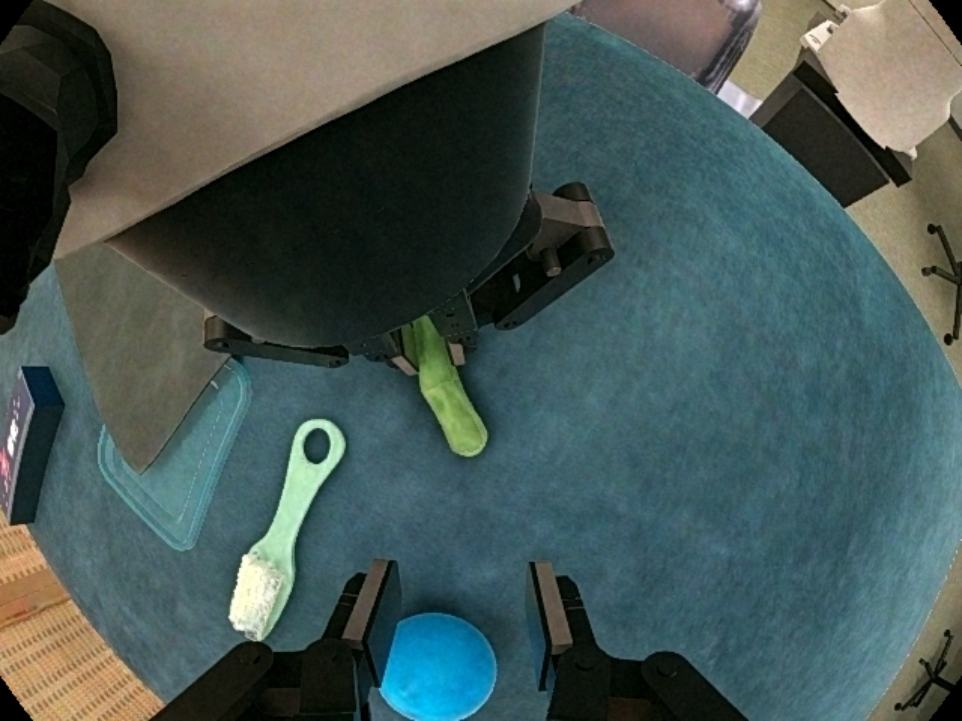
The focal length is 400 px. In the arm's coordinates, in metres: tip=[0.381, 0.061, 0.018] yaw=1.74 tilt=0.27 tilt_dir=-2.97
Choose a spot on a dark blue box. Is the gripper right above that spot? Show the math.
Dark blue box: pixel (33, 394)
Going straight down, the gripper lands at: (469, 514)
Offset right in the image ≈ -0.355 m
Offset up in the image ≈ 0.052 m
Image right, in the arm's axes = (cos(yaw), sin(yaw)) = (cos(1.74), sin(1.74)) = (-0.168, 0.986)
Image up, in the arm's axes = (-sin(yaw), cos(yaw)) = (-0.986, -0.168)
Move = offset right × image right + offset up × image up = -0.355 × (-0.168, 0.986) + 0.052 × (-0.986, -0.168) = (0.008, -0.359) m
Goal = tip + move = (0.381, 0.061) + (0.008, -0.359) = (0.389, -0.298) m
Distance to move = √(0.008² + (-0.359)²) = 0.359 m
Lined up (within 0.02 m)? 0.359 ≥ 0.02, so no
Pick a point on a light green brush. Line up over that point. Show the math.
Light green brush: pixel (256, 616)
Going straight down, the gripper lands at: (469, 514)
Offset right in the image ≈ -0.126 m
Offset up in the image ≈ -0.072 m
Image right, in the arm's axes = (cos(yaw), sin(yaw)) = (cos(1.74), sin(1.74)) = (-0.168, 0.986)
Image up, in the arm's axes = (-sin(yaw), cos(yaw)) = (-0.986, -0.168)
Move = offset right × image right + offset up × image up = -0.126 × (-0.168, 0.986) + (-0.072) × (-0.986, -0.168) = (0.092, -0.112) m
Goal = tip + move = (0.381, 0.061) + (0.092, -0.112) = (0.473, -0.051) m
Distance to move = √(0.092² + (-0.112)²) = 0.145 m
Already lined up (within 0.02 m)? 0.145 ≥ 0.02, so no
